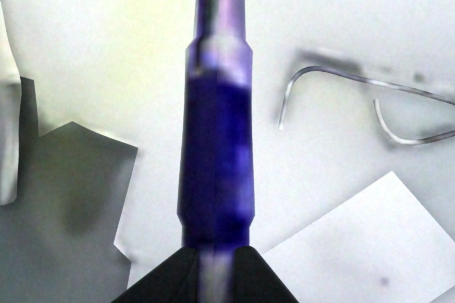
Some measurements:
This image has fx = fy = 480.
Distance from the fingertips to the wavy off-white strip: 0.193 metres.
To be in line with the white paper near <400, 249>, the fingertips should slide 0.079 metres to the right.
